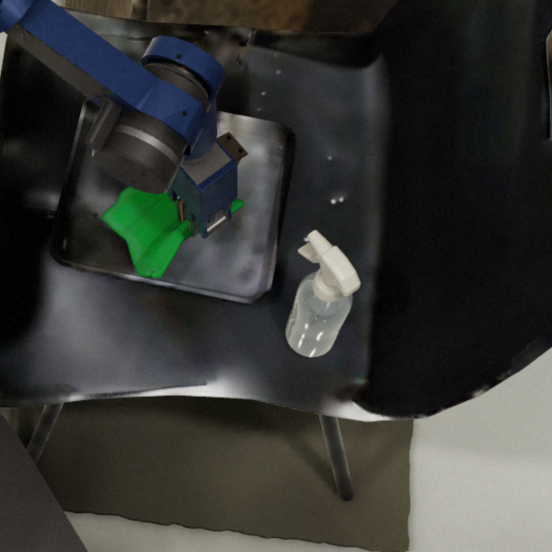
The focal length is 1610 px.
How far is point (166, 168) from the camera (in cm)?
116.9
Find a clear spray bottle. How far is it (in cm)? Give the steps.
Pixel: (317, 326)
Edge pixels: (292, 305), (340, 328)
Size in pixels = √((340 - 292)² + (328 - 305)²) = 53 px
Actual size ≈ 4.8 cm
Distance = focal length × actual size / size in pixels = 1610 × 4.8 / 53 = 145.8 cm
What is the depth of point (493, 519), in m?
1.916
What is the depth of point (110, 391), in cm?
151.7
